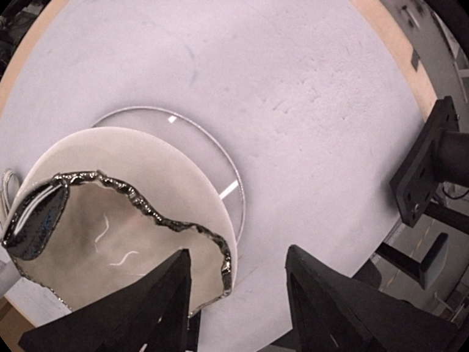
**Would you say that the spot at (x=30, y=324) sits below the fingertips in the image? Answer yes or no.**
Yes.

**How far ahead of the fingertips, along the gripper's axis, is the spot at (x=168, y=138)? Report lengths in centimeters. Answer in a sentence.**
The approach-axis offset between the TCP and the spot at (x=168, y=138) is 7.0 centimeters.

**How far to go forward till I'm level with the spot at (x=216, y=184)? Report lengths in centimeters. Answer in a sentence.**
The remaining forward travel before the fingers are even with the spot at (x=216, y=184) is 6.8 centimeters.

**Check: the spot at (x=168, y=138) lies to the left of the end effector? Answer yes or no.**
Yes.

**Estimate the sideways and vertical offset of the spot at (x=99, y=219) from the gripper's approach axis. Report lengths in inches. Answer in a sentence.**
In the gripper frame, pointing the fingers straight at the spot at (x=99, y=219) calls for a shift of 4.5 inches left and 0.5 inches down.

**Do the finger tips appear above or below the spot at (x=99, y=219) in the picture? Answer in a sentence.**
The finger tips appear below the spot at (x=99, y=219) in the picture.

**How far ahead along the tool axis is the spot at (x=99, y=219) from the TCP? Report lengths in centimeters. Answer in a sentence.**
The axial distance from the jaws to the spot at (x=99, y=219) is 4.2 centimeters.

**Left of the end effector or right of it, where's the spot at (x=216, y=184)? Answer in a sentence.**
With respect to the fingers, the spot at (x=216, y=184) is located on the left.

